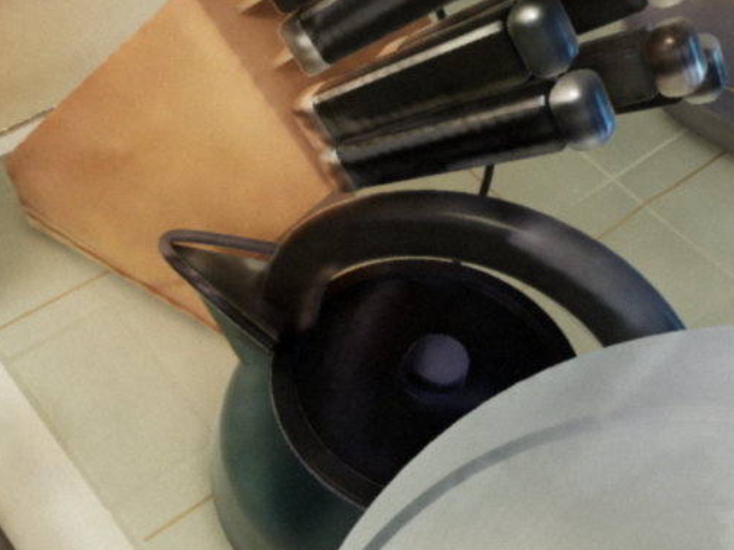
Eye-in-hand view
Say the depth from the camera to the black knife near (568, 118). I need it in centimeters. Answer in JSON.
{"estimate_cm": 28.9}
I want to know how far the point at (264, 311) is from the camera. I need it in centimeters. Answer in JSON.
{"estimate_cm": 37.3}
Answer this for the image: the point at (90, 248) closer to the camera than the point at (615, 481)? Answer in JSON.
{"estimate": false}
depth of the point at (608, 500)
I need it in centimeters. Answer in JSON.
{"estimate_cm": 15.6}
